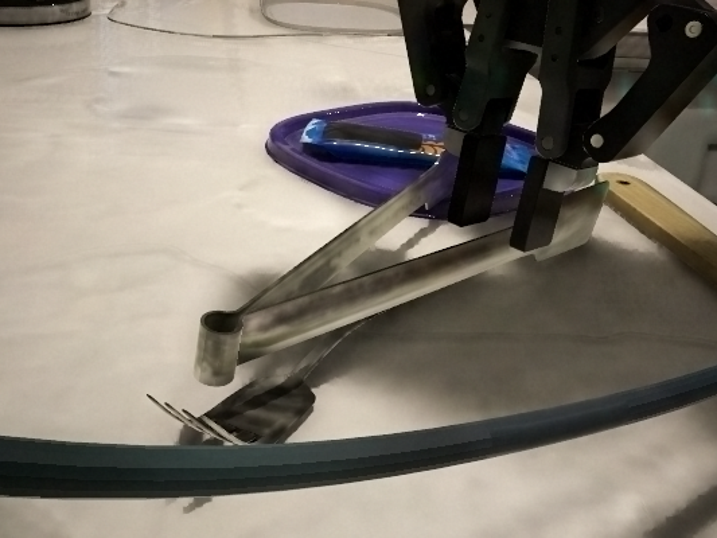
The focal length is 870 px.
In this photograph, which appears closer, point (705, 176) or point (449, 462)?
point (449, 462)

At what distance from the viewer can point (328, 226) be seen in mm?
425

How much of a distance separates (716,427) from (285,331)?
0.493 ft

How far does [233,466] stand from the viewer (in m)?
0.140

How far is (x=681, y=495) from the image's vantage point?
26.5cm

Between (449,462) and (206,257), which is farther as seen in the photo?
(206,257)

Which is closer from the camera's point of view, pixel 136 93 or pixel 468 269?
pixel 468 269

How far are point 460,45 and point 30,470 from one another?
0.937 feet

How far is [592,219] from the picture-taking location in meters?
0.420

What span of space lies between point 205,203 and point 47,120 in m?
0.164

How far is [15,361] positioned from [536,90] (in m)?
0.519

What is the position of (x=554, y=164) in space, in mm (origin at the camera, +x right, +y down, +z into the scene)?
(72, -38, 323)

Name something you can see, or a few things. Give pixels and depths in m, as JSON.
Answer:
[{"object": "metal fork", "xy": [277, 405], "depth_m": 0.282}]

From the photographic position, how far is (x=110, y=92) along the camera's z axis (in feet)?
1.981

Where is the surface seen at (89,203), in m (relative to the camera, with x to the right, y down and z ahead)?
(-0.133, -0.032, 0.424)

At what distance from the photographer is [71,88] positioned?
0.605m

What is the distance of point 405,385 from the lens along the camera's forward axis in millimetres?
305

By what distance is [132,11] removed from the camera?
0.872 meters
